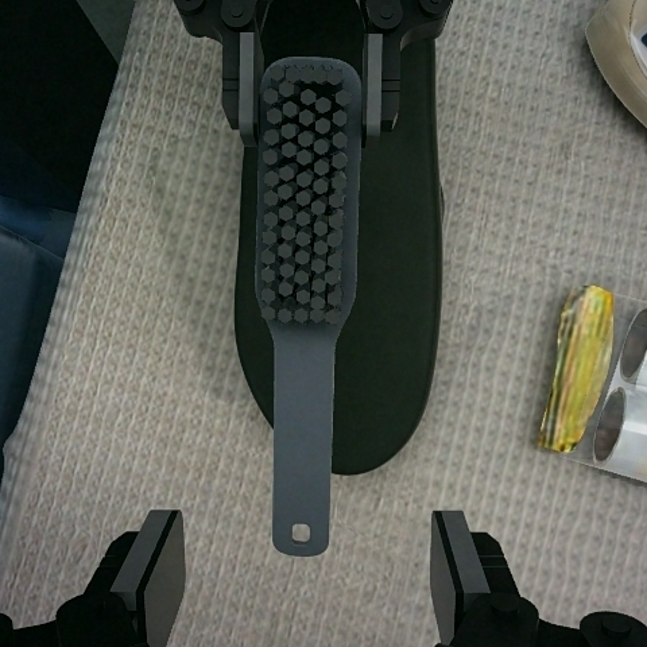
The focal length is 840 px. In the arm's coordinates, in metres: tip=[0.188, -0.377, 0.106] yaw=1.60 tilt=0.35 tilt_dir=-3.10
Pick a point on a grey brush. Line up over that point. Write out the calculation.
Grey brush: at (295, 147)
Going straight down, the gripper lands at: (323, 485)
Offset right in the image ~ -0.007 m
Offset up in the image ~ 0.123 m
Image right, in the arm's axes = (cos(yaw), sin(yaw)) = (cos(1.60), sin(1.60)) = (-0.029, 1.000)
Image up, in the arm's axes = (-sin(yaw), cos(yaw)) = (-1.000, -0.029)
Move = offset right * image right + offset up * image up = -0.007 * (-0.029, 1.000) + 0.123 * (-1.000, -0.029) = (-0.123, -0.011) m
Goal = tip + move = (0.188, -0.377) + (-0.123, -0.011) = (0.065, -0.388) m
Distance to move = sqrt((-0.123)**2 + (-0.011)**2) = 0.123 m
Already lined up (within 0.02 m)? 0.123 >= 0.02, so no
